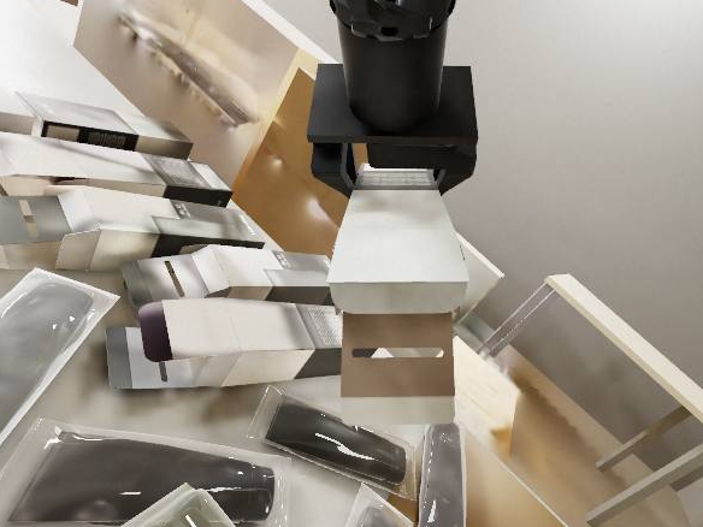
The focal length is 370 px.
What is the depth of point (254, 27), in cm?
142.2
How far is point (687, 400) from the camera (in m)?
1.525
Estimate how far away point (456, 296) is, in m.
0.166
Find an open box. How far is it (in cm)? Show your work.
Location: (242, 345)
Endpoints: (223, 297), (225, 386)
Size in the image = √((225 - 223)² + (386 - 297)²) = 89 px
True size ≈ 7.9 cm
Depth = focal length × true size / size in the image = 370 × 7.9 / 89 = 32.8 cm
